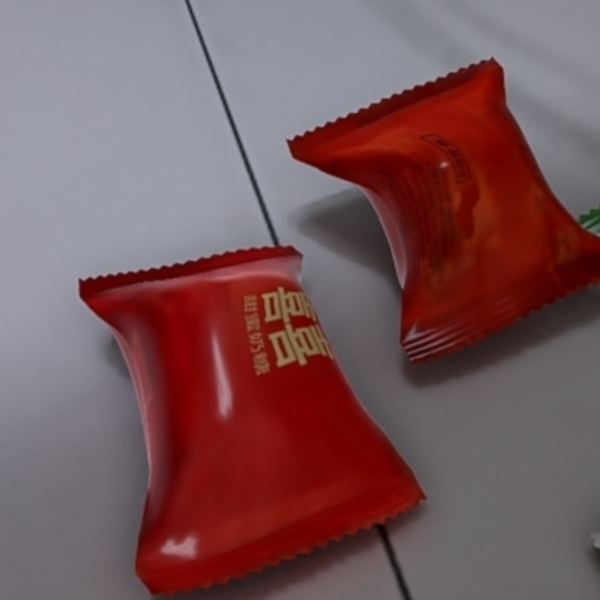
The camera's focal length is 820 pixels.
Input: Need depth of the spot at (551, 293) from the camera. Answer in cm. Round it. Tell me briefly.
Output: Depth: 15 cm.
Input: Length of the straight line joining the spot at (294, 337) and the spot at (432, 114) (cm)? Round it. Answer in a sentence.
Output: I get 6 cm.
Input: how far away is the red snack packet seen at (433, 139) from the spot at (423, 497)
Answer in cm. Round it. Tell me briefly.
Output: 7 cm or so.
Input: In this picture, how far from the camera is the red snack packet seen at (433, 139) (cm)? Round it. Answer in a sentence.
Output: It's 15 cm away.
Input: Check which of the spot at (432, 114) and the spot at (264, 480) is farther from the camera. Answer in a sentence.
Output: It's the spot at (432, 114).
